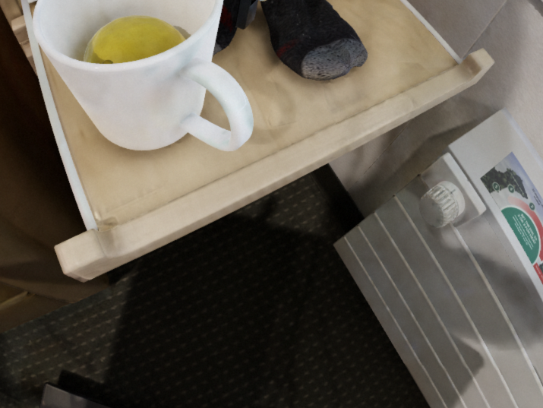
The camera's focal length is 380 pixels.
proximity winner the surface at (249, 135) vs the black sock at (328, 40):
surface at (249, 135)
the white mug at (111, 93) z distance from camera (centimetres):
15.8
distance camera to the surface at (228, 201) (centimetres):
23.5
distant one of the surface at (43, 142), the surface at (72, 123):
surface at (43, 142)
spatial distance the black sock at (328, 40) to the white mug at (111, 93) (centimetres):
18.4
